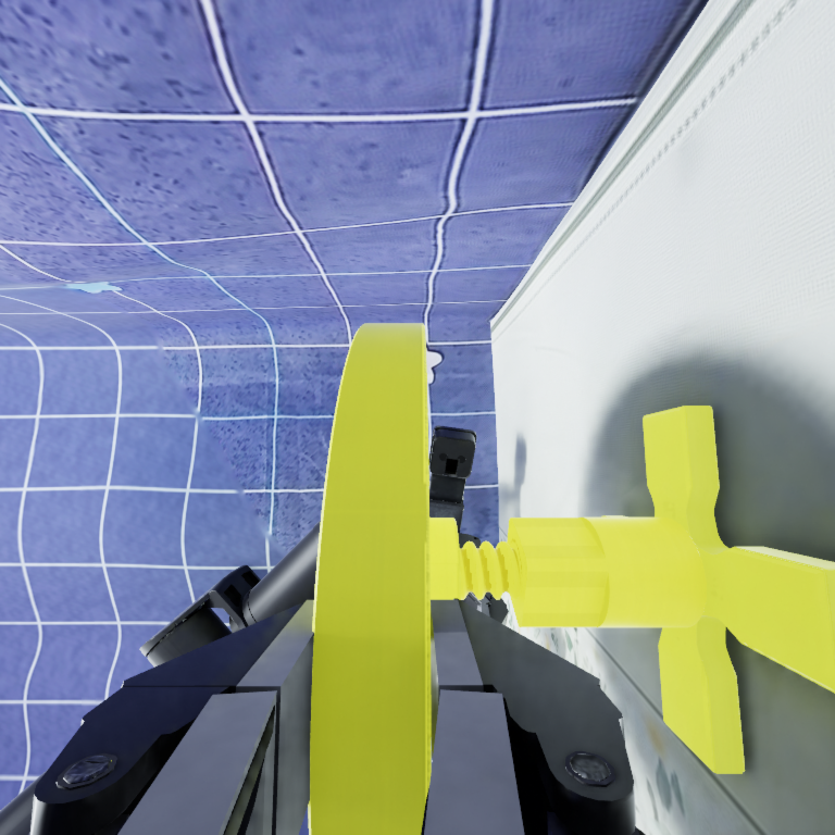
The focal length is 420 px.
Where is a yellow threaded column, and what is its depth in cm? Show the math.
Pixel: (559, 557)
Edge pixels: (582, 517), (582, 627)
Apparent size = 627 - 517 = 110 px
Real size ~ 4.1 cm
Distance from the camera = focal length * real size / apparent size = 420 * 4.1 / 110 = 15.7 cm
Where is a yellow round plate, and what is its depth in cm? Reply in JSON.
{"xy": [370, 471], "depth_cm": 8.5}
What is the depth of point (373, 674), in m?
0.072
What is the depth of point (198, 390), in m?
0.613
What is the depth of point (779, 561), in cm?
11.8
